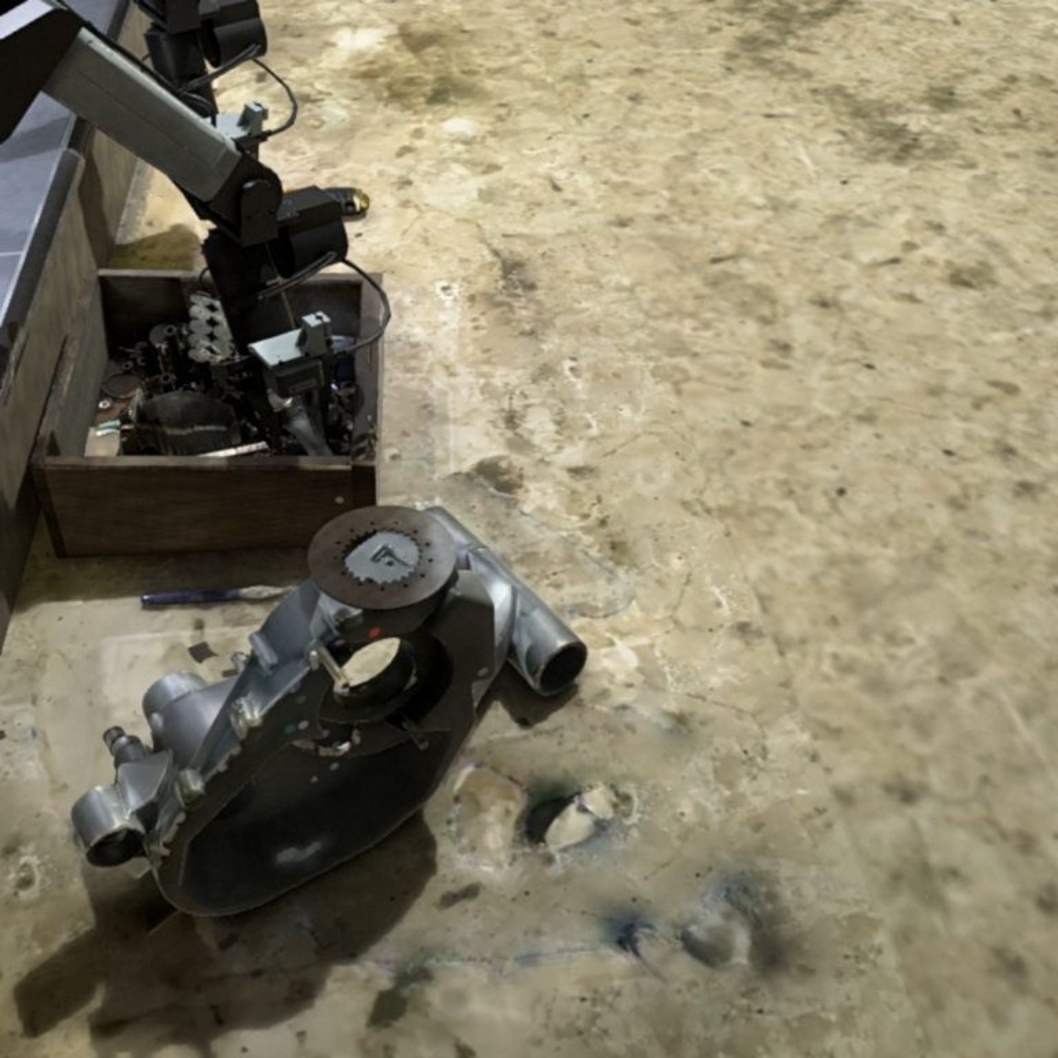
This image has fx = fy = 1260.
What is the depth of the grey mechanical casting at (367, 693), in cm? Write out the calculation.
Real size: about 39.3 cm
Edge pixels: (109, 867), (527, 586)
Size in the image = sqrt((527 - 109)^2 + (867 - 586)^2) = 504 px
Depth = focal length * real size / size in the image = 1260 * 39.3 / 504 = 98.2 cm
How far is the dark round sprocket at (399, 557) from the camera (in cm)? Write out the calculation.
Real size: about 9.8 cm
Edge pixels: (307, 557), (455, 557)
Size in the image = 455 - 307 = 148 px
Depth = focal length * real size / size in the image = 1260 * 9.8 / 148 = 83.4 cm
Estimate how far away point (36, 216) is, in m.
1.255
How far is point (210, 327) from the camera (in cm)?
127.7
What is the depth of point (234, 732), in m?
0.807
